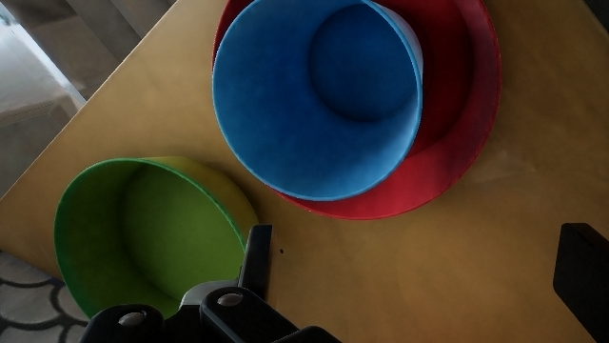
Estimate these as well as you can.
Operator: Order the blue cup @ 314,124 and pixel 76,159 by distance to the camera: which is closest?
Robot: Comparing the blue cup @ 314,124 and pixel 76,159, the smaller distance from the camera belongs to the blue cup @ 314,124.
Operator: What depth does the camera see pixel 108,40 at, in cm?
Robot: Measured from the camera, pixel 108,40 is 89.1 cm away.
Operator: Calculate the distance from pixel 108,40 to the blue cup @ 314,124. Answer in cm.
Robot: The segment joining pixel 108,40 and the blue cup @ 314,124 has a length of 73.6 cm.
